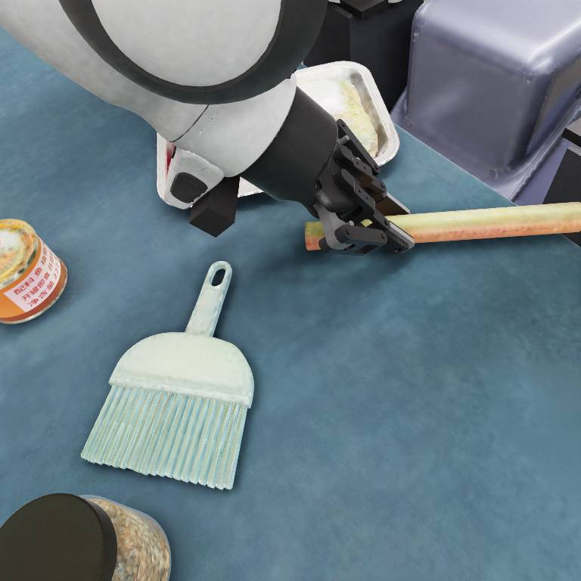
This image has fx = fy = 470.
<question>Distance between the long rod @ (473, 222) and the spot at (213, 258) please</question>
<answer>24.0 cm</answer>
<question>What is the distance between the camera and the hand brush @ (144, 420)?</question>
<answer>36.6 cm</answer>
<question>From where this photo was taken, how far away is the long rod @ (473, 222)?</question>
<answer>41.0 cm</answer>
